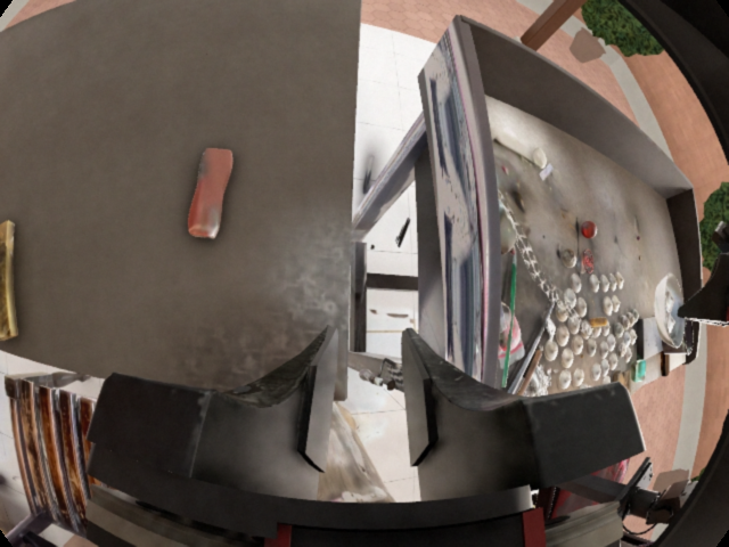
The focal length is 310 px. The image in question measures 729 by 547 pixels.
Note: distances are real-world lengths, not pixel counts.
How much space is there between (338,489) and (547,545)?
0.527 metres

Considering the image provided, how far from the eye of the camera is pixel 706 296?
240 mm

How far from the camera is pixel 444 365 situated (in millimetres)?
94

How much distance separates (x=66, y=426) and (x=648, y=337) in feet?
4.255

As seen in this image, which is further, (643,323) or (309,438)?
(643,323)

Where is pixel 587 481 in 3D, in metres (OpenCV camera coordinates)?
(0.524, 0.489, 0.468)

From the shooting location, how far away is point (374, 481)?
46.9cm

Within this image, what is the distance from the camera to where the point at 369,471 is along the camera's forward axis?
0.511m

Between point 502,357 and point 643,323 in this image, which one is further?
point 643,323

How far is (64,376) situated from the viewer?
610 mm

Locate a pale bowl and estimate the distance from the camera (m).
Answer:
(668,282), 0.290 m

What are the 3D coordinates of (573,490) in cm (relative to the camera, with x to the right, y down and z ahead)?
(51.0, 53.0, 49.2)

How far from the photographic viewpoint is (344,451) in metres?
0.588

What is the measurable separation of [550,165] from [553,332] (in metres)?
0.262

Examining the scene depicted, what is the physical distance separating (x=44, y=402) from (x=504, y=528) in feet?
3.107

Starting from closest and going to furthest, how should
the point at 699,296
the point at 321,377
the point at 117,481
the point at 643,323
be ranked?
the point at 117,481
the point at 321,377
the point at 699,296
the point at 643,323

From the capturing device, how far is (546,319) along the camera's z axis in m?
0.342

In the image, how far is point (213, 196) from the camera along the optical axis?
228 millimetres
